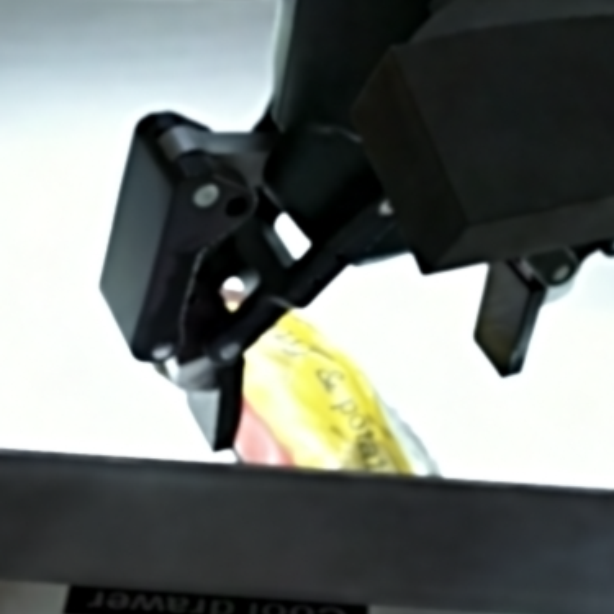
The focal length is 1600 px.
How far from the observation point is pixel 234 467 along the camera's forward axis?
12.36 inches

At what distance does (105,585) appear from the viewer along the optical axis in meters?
0.276

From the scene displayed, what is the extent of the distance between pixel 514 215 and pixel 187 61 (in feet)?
1.622

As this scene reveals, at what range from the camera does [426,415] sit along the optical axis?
552 millimetres

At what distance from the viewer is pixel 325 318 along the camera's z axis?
594 millimetres

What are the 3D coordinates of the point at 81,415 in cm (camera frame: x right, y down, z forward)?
(-7.7, 3.7, 54.5)

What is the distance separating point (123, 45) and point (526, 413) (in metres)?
0.308

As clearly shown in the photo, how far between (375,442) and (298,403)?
29 mm

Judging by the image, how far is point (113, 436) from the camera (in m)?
0.537

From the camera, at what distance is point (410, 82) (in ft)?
0.915

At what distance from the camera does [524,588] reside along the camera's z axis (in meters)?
0.279

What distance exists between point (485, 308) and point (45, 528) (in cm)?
21.7

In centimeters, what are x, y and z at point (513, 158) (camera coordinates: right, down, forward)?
(3.6, -2.6, 27.8)

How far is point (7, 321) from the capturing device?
0.584 metres

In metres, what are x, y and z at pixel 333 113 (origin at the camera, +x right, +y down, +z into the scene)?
(0.006, -0.044, 0.362)

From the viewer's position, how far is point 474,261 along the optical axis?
28.7 cm
